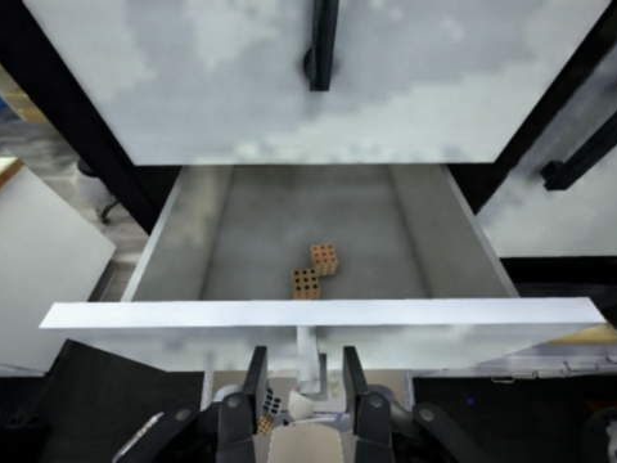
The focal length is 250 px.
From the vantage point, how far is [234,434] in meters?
0.09

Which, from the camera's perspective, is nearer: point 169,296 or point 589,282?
point 169,296

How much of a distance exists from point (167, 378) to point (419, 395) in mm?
1368

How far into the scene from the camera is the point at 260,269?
0.33 meters

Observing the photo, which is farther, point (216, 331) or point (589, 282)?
point (589, 282)

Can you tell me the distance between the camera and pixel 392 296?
306 mm

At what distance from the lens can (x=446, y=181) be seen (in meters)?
0.27

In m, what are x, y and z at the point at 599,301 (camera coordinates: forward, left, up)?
(0.400, -0.466, -0.113)

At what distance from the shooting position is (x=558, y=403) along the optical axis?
4.246ft

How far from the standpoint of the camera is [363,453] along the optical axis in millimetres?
78

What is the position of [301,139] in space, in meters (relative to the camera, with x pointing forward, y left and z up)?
(0.205, 0.007, 0.077)

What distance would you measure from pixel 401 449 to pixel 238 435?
0.06 meters

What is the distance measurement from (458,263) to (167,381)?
5.360 ft

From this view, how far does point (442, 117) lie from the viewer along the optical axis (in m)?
0.19

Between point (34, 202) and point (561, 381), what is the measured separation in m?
2.95

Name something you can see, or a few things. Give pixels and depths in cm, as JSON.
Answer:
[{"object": "dotted cube", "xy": [324, 259], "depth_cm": 29.9}]

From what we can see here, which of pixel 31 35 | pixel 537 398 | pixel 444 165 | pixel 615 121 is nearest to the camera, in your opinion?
pixel 31 35

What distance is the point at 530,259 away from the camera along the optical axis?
1.186 feet
